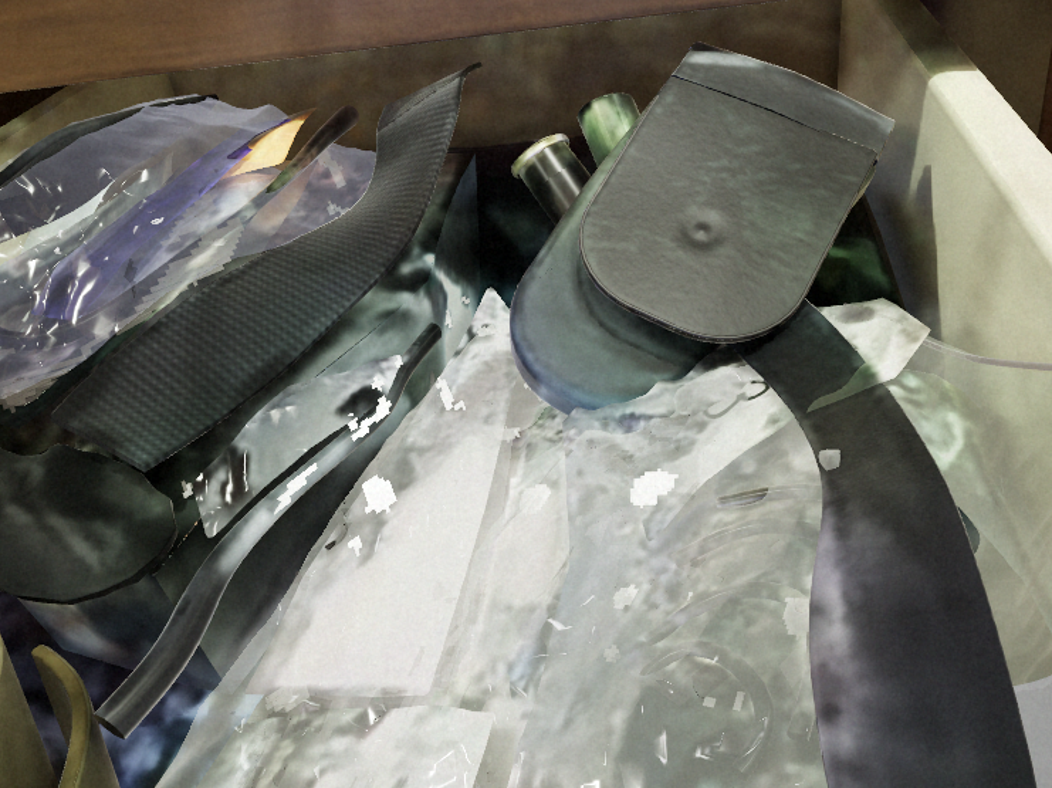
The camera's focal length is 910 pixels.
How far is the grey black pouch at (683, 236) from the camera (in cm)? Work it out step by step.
True span ≈ 5.5 cm
Edge pixels: (592, 176), (794, 311)
Apparent span = √((794 - 592)² + (311 - 176)²) = 243 px
Depth = focal length × true span / apparent span = 910 × 5.5 / 243 = 20.6 cm
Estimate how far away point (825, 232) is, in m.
0.195
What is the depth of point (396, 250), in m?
0.206
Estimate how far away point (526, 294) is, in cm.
20.4
